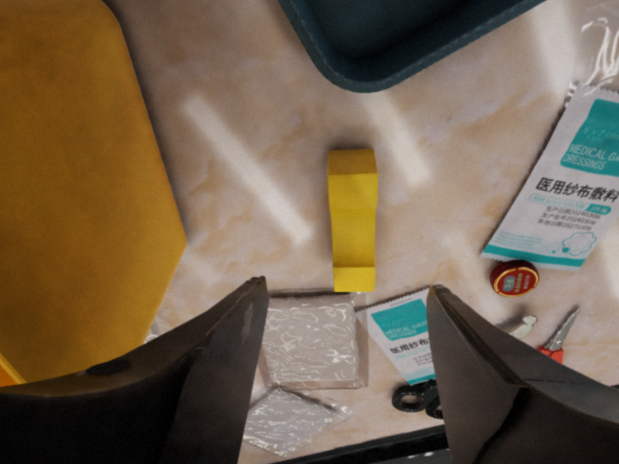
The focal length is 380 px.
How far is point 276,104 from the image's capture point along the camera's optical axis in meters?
0.183

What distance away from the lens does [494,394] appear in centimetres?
8.1

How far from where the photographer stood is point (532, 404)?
68 mm

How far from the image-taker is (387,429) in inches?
14.37

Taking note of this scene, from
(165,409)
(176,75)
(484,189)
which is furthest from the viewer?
(484,189)

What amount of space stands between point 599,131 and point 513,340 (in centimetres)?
14.1

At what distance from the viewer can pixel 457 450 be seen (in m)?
0.108

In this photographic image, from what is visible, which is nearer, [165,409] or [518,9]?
[165,409]

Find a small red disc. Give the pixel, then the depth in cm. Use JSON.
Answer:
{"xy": [523, 280], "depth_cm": 22.9}

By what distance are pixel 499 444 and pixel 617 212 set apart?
0.180 m

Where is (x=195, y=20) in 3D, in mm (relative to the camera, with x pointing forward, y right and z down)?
(164, -49, -90)

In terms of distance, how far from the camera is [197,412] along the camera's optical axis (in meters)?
0.087

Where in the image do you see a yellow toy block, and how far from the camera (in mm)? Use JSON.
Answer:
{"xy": [344, 193], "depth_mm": 180}

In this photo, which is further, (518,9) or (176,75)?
(176,75)

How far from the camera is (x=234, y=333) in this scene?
111 mm

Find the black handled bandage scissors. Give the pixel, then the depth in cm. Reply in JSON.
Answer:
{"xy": [421, 392], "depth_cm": 31.0}

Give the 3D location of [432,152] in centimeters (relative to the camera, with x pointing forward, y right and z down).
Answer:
(19.3, 6.2, -4.0)

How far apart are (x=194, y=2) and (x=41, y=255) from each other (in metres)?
0.117

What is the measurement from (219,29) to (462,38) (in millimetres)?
99

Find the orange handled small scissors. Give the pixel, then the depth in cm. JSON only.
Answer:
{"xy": [557, 339], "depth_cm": 26.6}

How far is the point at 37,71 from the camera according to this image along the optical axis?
11.5 centimetres
